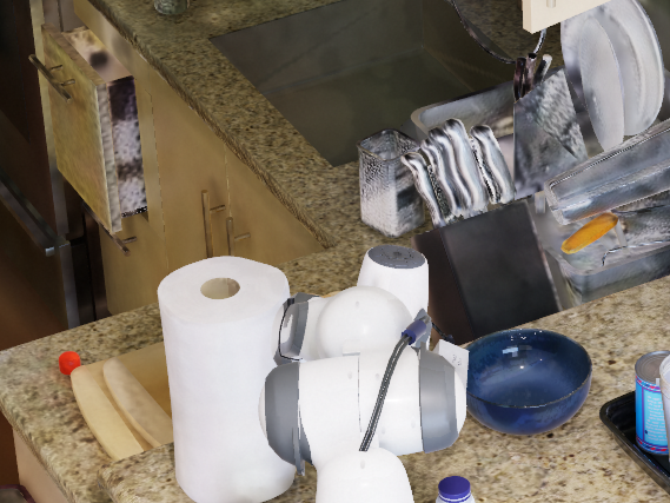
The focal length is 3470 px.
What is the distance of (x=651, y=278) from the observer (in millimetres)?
4869

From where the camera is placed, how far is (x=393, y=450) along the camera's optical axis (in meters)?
3.670

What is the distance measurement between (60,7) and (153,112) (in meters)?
0.386

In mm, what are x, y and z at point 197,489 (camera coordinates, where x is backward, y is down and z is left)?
(-4350, 298, 172)

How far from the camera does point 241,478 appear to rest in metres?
4.328

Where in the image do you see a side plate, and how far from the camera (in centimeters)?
[604,59], 508.6 centimeters

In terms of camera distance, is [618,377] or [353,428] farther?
[618,377]

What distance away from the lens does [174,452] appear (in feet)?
14.402

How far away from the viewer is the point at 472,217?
15.415 feet

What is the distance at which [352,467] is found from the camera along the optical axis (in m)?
3.607

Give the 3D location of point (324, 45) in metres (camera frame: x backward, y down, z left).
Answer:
(-5.715, -0.339, 0.017)

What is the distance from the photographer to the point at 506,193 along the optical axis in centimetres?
474.6

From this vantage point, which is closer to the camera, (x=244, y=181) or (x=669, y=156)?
(x=669, y=156)

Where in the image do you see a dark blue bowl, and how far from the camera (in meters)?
(531, 382), 4.528 meters

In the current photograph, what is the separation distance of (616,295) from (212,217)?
1081 millimetres

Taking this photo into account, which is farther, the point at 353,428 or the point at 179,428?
the point at 179,428

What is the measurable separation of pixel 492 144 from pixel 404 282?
66.6cm

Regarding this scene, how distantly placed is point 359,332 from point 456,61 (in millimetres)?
2030

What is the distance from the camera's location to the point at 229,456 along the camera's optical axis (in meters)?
4.308
